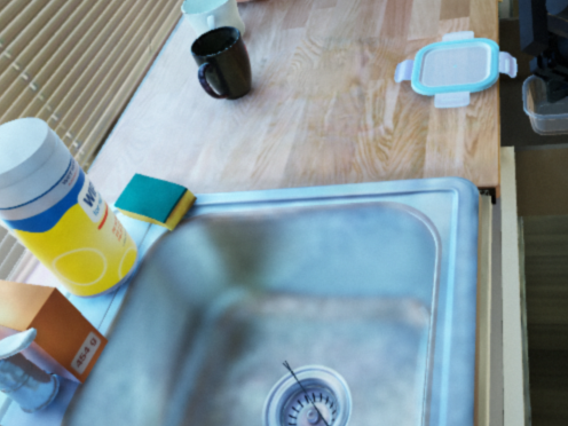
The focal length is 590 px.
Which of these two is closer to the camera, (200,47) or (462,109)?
(462,109)

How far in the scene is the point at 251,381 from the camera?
0.857 metres

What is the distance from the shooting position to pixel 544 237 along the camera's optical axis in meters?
1.707

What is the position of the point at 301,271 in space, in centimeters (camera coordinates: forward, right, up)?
(87.3, 2.7, -8.6)

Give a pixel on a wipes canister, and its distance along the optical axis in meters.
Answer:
[48,175], 0.664 meters

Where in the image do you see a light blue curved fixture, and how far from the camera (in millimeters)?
(41, 387), 687 millimeters

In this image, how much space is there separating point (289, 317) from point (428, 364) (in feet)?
1.173

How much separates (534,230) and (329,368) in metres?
1.145

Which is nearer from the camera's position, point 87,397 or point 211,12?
point 87,397

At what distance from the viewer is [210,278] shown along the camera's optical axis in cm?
90.6

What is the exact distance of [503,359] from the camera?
59.7 cm

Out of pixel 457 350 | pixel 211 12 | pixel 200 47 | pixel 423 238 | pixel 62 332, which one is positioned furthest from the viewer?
pixel 211 12

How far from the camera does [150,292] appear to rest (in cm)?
81.3

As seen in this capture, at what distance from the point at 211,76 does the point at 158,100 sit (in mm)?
162

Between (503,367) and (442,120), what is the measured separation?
14.49 inches

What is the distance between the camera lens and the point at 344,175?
80.9 centimetres

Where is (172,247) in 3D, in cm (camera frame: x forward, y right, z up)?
(84.6, -15.5, -4.9)

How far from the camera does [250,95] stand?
1009 millimetres

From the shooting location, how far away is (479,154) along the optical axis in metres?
0.758
